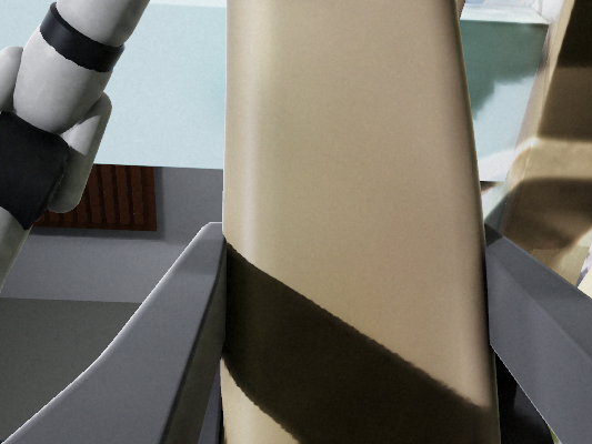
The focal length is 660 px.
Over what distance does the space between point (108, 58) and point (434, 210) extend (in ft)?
1.59

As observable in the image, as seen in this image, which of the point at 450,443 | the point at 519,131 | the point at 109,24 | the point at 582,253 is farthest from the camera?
the point at 582,253

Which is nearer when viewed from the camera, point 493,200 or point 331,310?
point 331,310

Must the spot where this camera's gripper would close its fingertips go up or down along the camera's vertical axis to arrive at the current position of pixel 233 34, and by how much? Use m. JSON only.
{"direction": "up", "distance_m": 0.027}

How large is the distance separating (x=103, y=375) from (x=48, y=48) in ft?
1.65

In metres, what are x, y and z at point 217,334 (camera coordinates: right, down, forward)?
(-0.008, 0.011, 0.065)

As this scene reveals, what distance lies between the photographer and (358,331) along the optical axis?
0.235 ft

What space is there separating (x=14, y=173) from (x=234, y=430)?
0.48 metres

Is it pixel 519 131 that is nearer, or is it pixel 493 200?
pixel 519 131

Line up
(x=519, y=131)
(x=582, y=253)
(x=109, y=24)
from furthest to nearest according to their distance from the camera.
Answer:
(x=582, y=253) → (x=519, y=131) → (x=109, y=24)

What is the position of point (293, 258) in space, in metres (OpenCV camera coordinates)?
(0.000, 0.004, 0.073)

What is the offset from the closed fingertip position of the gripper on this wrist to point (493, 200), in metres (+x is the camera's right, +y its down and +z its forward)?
(0.302, -0.038, 0.947)

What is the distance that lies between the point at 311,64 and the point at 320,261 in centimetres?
2.2

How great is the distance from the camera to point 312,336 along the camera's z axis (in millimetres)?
72

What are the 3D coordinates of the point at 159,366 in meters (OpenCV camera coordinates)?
(-0.010, 0.011, 0.049)

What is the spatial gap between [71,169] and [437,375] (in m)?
0.52

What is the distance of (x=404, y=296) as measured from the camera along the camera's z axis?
72mm

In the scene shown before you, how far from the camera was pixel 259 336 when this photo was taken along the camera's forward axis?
0.237 ft

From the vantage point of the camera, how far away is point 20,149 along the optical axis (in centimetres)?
50.4

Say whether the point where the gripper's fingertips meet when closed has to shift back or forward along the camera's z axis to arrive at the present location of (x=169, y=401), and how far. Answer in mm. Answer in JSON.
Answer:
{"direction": "back", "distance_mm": 42}

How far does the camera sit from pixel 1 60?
51.0 cm

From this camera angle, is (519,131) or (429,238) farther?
(519,131)

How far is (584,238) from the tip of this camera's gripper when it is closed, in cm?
100.5

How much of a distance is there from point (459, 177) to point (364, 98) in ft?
0.04

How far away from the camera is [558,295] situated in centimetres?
6.2

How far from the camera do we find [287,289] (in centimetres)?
7.2

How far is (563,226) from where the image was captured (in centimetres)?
98.4
